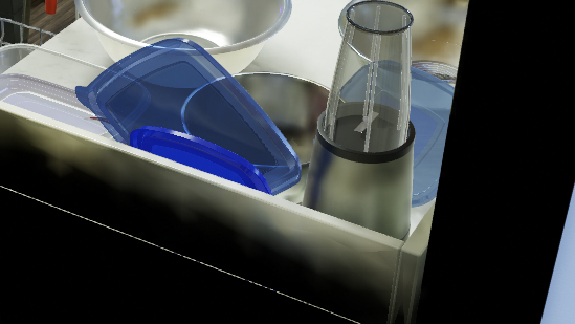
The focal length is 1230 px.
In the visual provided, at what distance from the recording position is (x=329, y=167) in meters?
1.227

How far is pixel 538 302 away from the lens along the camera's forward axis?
1141 mm

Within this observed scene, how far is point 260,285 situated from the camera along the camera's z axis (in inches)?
51.01

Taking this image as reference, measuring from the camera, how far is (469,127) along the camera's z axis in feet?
3.541

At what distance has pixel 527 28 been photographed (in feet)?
3.309

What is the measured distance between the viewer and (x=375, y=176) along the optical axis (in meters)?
1.217

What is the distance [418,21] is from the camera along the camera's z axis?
1.716 m

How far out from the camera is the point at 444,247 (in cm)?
115.7
